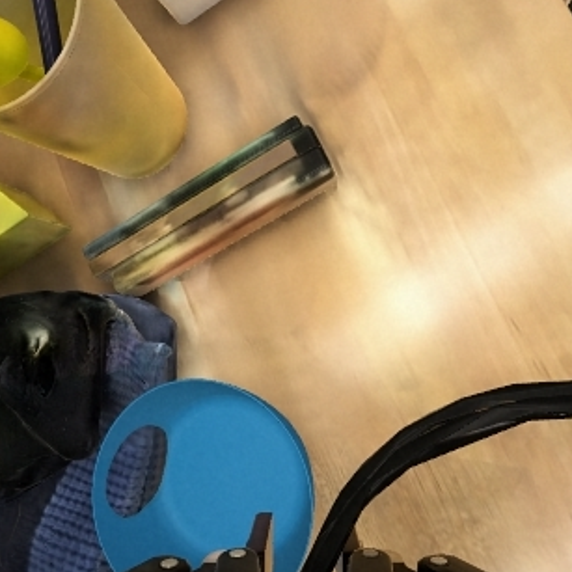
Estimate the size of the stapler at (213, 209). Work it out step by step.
Real size ≈ 15.6 cm
Opposite edges: (98, 279), (322, 145)
Apparent size = √((322 − 98)² + (279 − 145)²) = 261 px
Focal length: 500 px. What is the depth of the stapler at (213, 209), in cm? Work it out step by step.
Depth = focal length × real size / apparent size = 500 × 15.6 / 261 = 29.9 cm
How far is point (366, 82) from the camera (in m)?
0.29
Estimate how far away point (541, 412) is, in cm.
11.0
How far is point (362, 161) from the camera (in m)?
0.29
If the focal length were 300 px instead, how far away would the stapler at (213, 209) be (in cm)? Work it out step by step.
Depth = focal length × real size / apparent size = 300 × 15.6 / 261 = 17.9 cm
